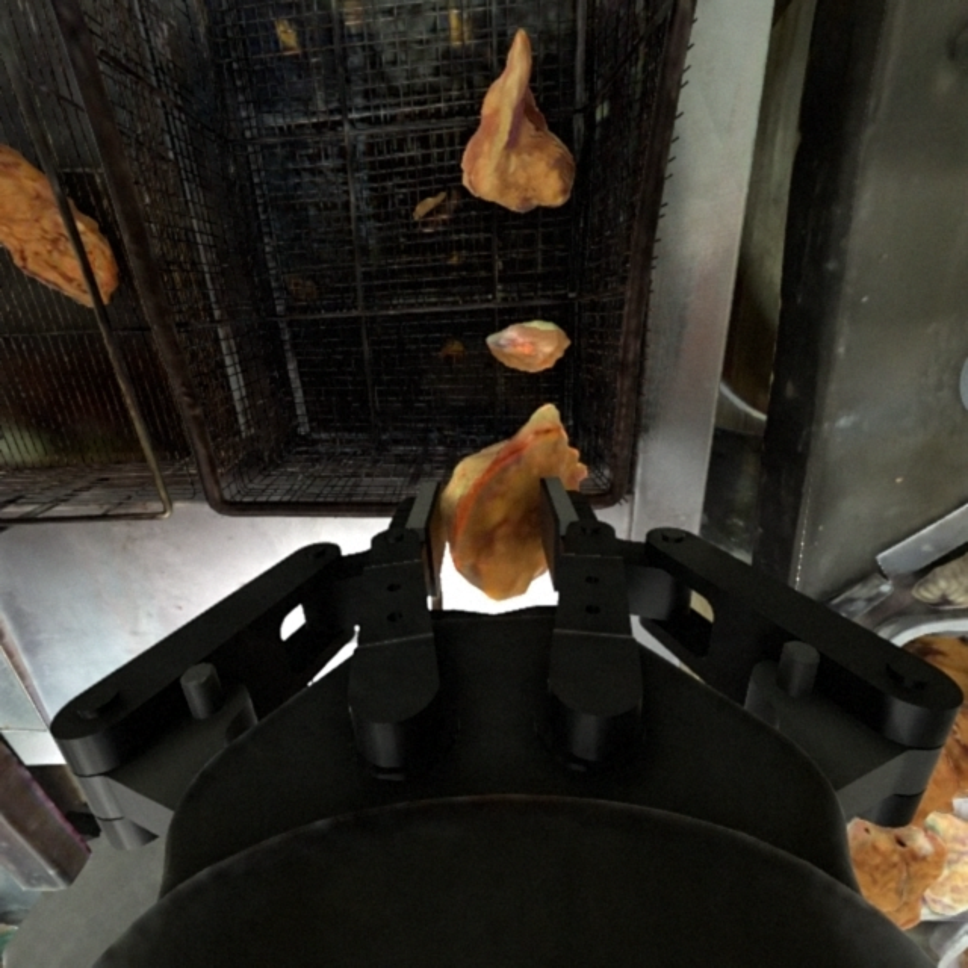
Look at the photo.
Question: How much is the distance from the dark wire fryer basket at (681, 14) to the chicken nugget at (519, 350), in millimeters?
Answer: 176

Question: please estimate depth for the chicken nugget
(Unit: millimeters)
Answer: 326

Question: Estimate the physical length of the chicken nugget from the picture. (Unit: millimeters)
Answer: 53

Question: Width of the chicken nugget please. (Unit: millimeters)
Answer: 35

